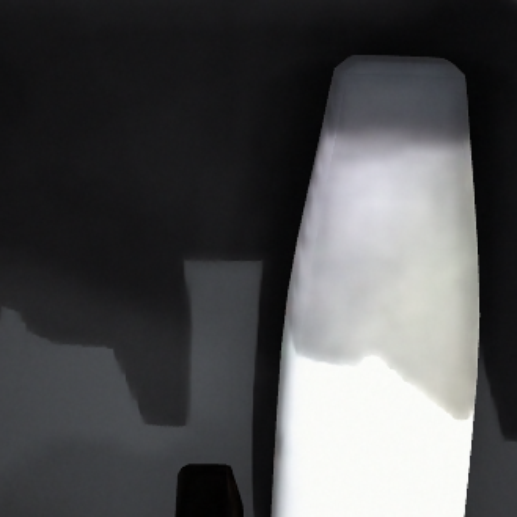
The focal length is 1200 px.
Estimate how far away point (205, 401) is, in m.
0.194
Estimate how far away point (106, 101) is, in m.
0.183
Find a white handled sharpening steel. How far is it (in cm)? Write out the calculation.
Location: (388, 148)
Opposite edges: (289, 288), (479, 300)
Apparent span = √((479 - 289)² + (300 - 288)²) = 190 px
Real span ≈ 2.7 cm
Depth = focal length · real span / apparent span = 1200 · 2.7 / 190 = 17.1 cm
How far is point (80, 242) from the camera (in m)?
0.188
